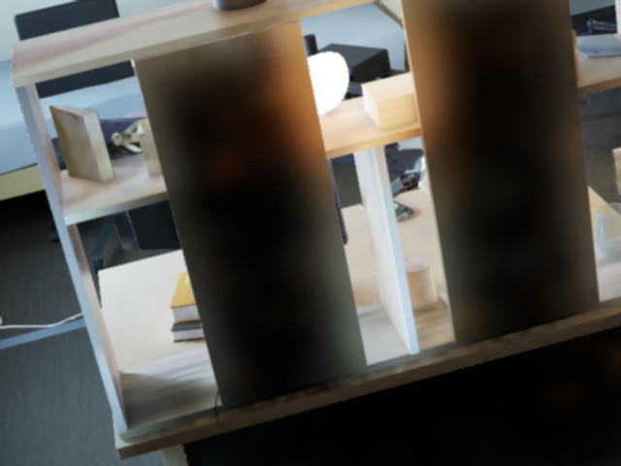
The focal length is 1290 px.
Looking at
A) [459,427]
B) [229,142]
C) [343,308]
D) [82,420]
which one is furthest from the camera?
[82,420]

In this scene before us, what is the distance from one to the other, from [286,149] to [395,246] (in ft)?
0.986

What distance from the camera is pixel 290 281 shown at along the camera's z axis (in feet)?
8.009

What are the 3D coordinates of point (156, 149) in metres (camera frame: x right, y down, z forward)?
(-0.273, -0.149, 2.286)

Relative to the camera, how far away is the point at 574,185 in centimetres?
248.5

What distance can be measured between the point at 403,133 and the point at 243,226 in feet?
1.122

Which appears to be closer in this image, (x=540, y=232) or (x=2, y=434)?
(x=540, y=232)

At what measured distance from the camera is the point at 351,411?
261.1 centimetres

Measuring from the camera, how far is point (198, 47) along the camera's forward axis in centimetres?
222.9

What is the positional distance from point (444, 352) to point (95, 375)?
2045 millimetres

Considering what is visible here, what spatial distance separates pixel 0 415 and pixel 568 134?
97.32 inches

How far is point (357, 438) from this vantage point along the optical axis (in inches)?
103.90

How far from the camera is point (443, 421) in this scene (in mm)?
2663

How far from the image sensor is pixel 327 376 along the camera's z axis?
253.9 centimetres

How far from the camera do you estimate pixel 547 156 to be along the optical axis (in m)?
2.448

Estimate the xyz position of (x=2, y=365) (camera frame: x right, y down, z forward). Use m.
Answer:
(-1.086, 0.467, 4.539)

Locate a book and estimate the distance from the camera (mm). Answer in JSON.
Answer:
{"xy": [193, 330], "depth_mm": 2815}
